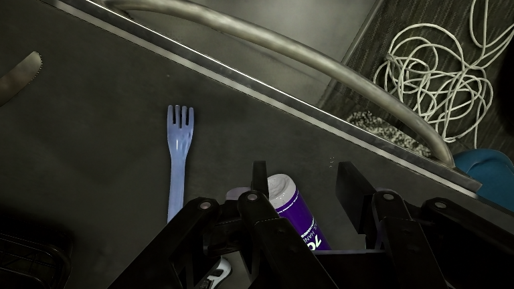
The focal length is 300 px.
**How far apart are the fingertips and the blue plastic fork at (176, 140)?
Options: 11.6 centimetres | 18.4 centimetres | 7.3 centimetres**
18.4 centimetres

**The table knife on the left side of the tool?
Options: No | Yes**
Yes

**Is the black dish rack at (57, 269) located at the right of the gripper, in this picture?
Options: No | Yes**
No

**How far left or right of the fingertips is point (348, 77)?
Options: 10.7 centimetres to the right | 10.7 centimetres to the left**
10.7 centimetres to the right

**Please state the horizontal and vertical adjustment that aligns the gripper's axis with point (251, 96).
Options: 2.4 centimetres to the left, 1.3 centimetres up | 2.4 centimetres to the right, 1.3 centimetres up**
2.4 centimetres to the left, 1.3 centimetres up

**Find: distance between gripper tips and point (70, 144).
Options: 25.7 centimetres | 41.3 centimetres**
25.7 centimetres

**How far is point (251, 96) beyond where the jaws currently end, along the gripper axis?
Options: 8.8 centimetres | 15.7 centimetres | 4.9 centimetres**
15.7 centimetres

